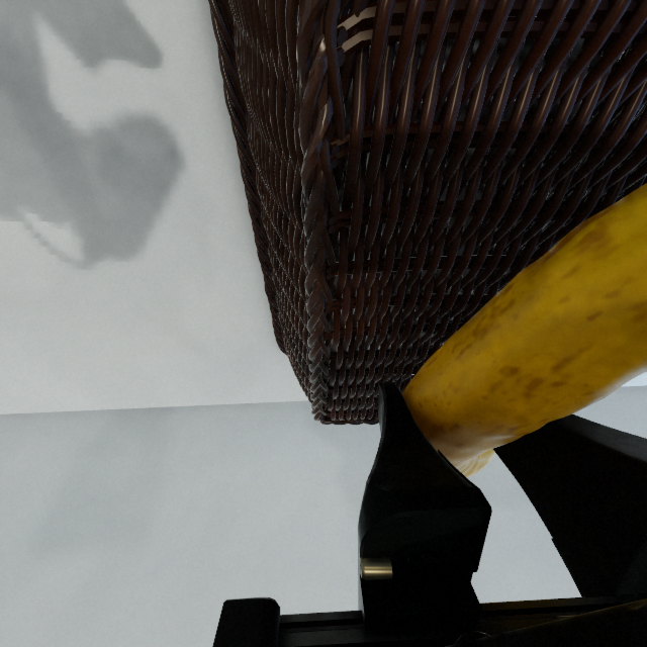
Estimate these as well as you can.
For this image, determine the depth of the dark brown woven basket at <304, 120>. In centimeters, please. Answer in JSON. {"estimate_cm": 6.3}
How distant is the dark brown woven basket at <304, 120> from point <115, 281> (centimeters)? Answer in JSON. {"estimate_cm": 21.9}
For point <20, 96> and point <204, 505>, whose distance to the camera is larger? Answer in JSON. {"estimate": "point <204, 505>"}
Going by depth from the camera, is point <424, 380> the nearer one relative to point <58, 502>? Answer in JSON. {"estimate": true}
Guess how far point <115, 281> is from the lens. In centimeters, please. Answer in JSON. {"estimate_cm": 21.0}
Between point <558, 461> and point <142, 373>, which is at greater depth? Answer in JSON. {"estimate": "point <142, 373>"}
